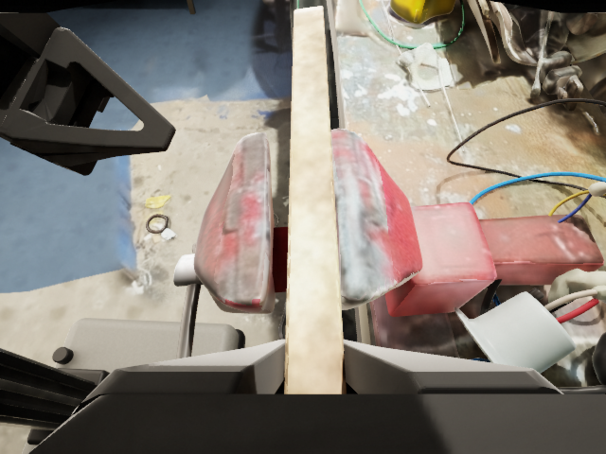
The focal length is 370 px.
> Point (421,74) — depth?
The camera is 416 mm from point (421,74).
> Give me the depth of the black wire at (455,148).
296 mm or so.
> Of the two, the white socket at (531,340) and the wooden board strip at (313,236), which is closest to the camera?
The wooden board strip is in front.
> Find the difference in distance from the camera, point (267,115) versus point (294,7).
Around 441 mm deeper.
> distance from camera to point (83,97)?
Estimated at 214 mm.
